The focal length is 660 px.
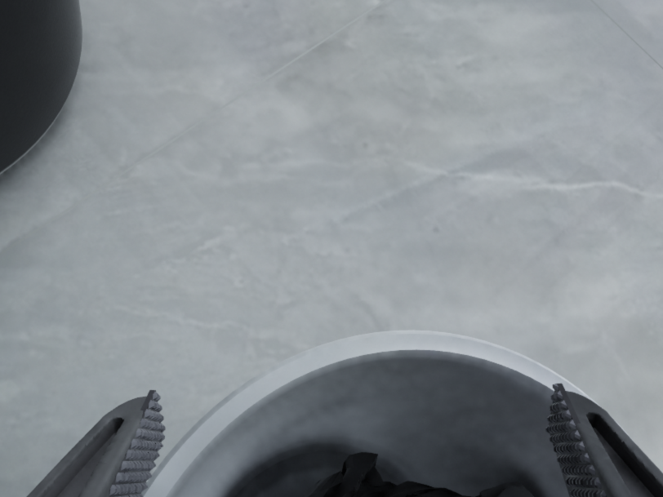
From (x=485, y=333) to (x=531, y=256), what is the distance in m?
0.084

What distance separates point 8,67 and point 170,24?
197 mm

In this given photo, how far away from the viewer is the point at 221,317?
0.493 metres

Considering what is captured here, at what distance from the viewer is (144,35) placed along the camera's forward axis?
0.561m

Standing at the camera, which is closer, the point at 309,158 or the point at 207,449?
the point at 207,449

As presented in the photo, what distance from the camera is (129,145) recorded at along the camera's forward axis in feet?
1.721

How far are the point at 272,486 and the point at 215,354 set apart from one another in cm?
10.1

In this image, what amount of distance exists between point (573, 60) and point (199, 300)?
43.3 cm

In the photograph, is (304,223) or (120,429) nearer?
(120,429)

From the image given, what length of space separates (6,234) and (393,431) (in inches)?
12.21

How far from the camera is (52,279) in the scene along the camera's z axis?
0.479 m

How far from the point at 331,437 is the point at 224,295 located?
0.135m

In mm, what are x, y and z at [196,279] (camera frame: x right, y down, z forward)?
(-101, 23, 499)

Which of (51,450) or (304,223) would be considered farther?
(304,223)

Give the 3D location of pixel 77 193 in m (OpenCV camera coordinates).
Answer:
(-0.192, -0.042, 0.504)

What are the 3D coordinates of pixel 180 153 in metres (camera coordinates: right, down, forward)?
(-0.121, -0.076, 0.531)

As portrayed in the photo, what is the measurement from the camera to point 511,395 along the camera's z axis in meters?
0.276

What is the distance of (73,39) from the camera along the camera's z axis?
480 millimetres

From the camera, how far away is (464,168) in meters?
0.577

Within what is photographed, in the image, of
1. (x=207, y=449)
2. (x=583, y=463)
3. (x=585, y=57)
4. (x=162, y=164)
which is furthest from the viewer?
(x=585, y=57)

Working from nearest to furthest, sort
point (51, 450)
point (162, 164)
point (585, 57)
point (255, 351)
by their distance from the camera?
point (51, 450)
point (255, 351)
point (162, 164)
point (585, 57)

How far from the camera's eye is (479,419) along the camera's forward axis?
1.035ft

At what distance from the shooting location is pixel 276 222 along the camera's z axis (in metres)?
0.526
